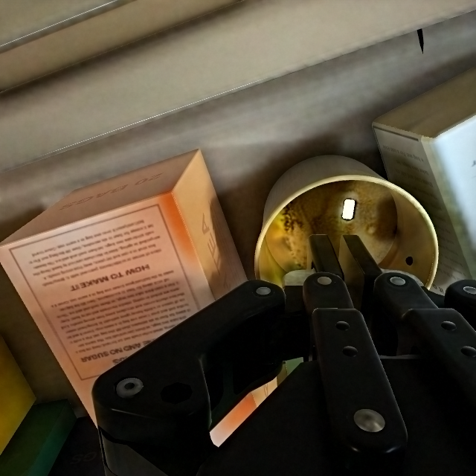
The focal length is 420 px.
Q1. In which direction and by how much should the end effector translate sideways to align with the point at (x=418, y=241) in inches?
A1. 1.5 inches right

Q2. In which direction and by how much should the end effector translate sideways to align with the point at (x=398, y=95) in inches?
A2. 1.4 inches right

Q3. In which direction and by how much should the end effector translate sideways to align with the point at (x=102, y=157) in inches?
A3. 4.1 inches left

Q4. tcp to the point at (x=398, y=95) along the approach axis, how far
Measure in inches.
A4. 2.1 inches

